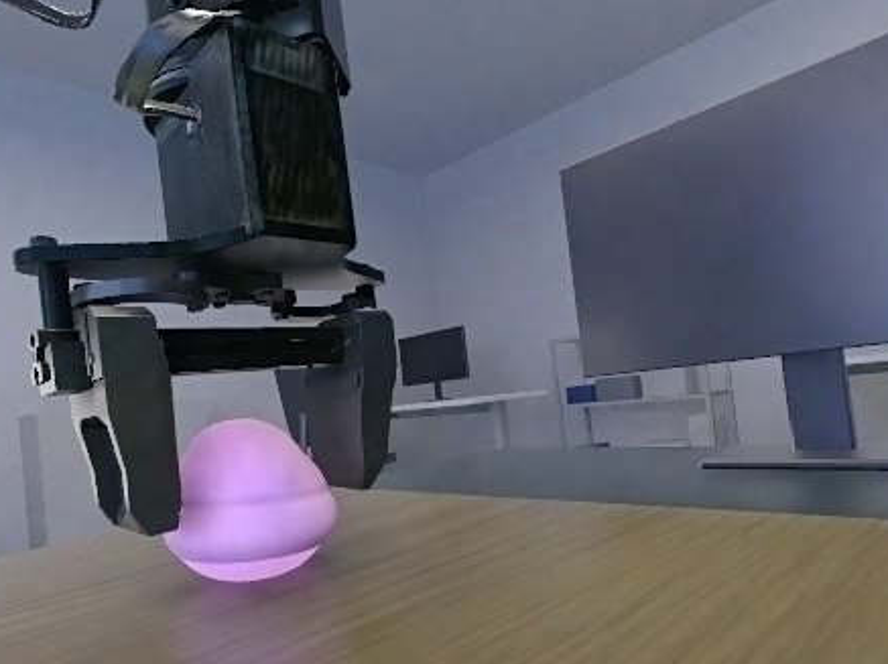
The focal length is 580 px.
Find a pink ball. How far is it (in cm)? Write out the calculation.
Pixel: (271, 486)
Edges: (187, 450), (301, 564)
Size in the image = sqrt((301 - 187)**2 + (564 - 450)**2) = 161 px
Actual size ~ 4.0 cm
Depth = focal length * actual size / size in the image = 580 * 4.0 / 161 = 14.4 cm
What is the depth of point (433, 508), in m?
0.21
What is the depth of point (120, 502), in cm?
13.8
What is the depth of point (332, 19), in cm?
14.5
